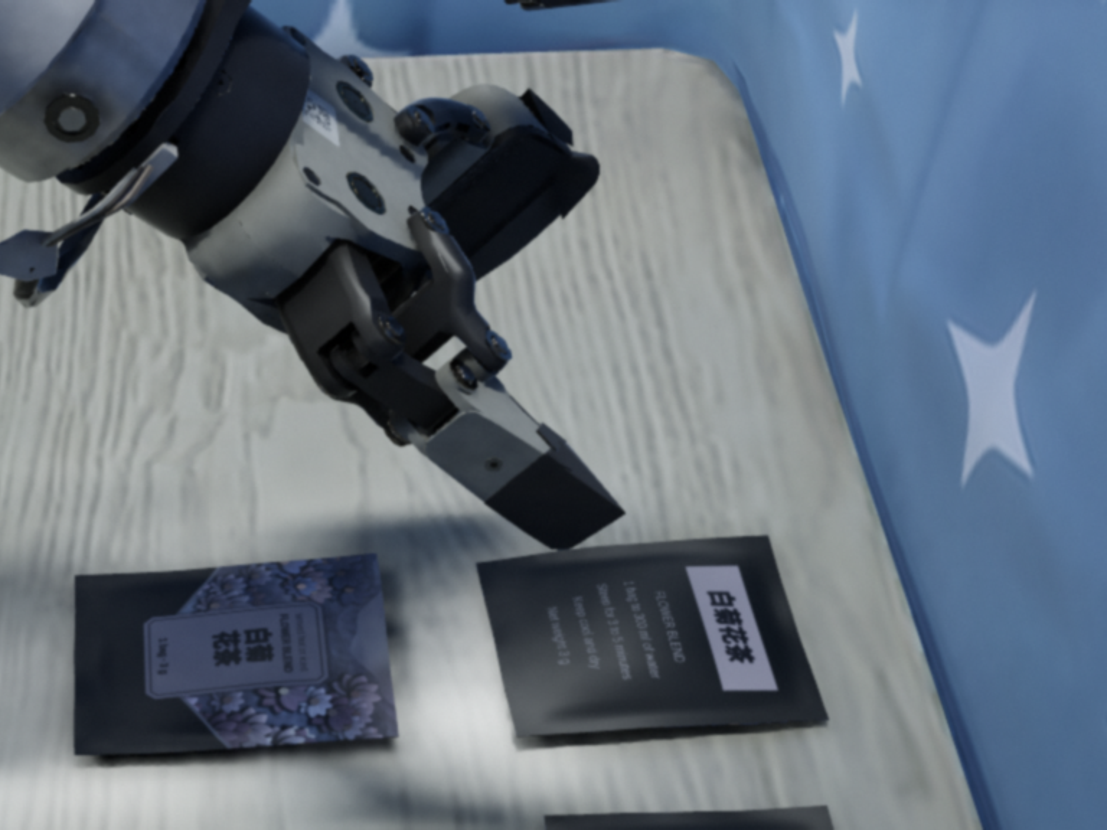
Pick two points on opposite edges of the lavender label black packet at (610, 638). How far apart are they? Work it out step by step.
Actual size ≈ 8.9 cm
Endpoints: (494, 645), (796, 627)
Size in the image = √((796 − 494)² + (645 − 627)²) = 303 px
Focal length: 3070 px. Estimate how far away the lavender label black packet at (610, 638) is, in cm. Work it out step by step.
Distance from the camera = focal length × actual size ÷ size in the image = 3070 × 8.9 ÷ 303 = 90.2 cm
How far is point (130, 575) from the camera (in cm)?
90.4
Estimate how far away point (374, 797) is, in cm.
83.7
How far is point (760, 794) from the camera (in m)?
0.842
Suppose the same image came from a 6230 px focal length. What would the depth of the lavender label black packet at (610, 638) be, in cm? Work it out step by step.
Distance from the camera = focal length × actual size ÷ size in the image = 6230 × 8.9 ÷ 303 = 183.0 cm
